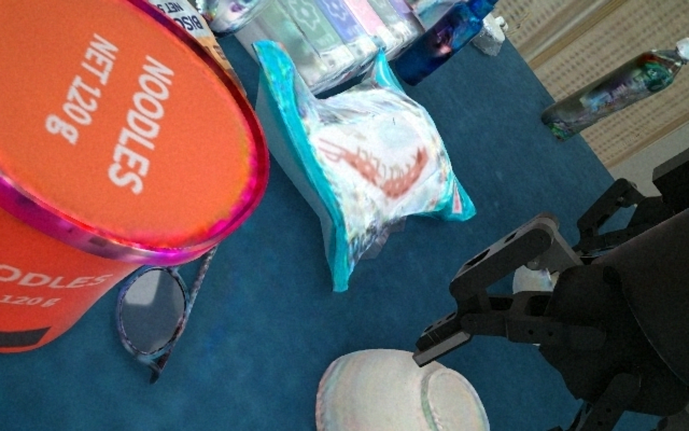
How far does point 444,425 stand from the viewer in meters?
0.36

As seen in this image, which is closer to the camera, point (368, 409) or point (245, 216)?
point (245, 216)

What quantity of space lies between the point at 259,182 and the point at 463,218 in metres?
0.37

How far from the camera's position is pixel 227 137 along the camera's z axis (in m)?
0.25

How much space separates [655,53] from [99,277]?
952 millimetres

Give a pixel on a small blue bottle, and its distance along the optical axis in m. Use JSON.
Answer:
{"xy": [466, 12], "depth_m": 0.671}

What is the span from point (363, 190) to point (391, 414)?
6.63 inches

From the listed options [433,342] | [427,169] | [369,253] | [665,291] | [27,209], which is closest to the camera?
[27,209]

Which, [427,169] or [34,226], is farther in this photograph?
[427,169]

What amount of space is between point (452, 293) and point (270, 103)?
0.19m

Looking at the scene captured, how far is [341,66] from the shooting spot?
0.53 meters

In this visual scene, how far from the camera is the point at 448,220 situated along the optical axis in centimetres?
57.9

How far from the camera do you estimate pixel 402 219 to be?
560mm

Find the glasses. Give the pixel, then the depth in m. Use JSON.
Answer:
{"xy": [148, 331], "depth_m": 0.316}

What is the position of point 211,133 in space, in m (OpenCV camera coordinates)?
(-0.050, -0.031, 0.248)

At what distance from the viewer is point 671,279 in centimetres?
26.6

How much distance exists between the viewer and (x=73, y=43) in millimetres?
222

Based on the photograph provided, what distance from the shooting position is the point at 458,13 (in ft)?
2.21

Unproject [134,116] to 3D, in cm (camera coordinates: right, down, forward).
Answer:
(-7.2, -3.4, 22.5)
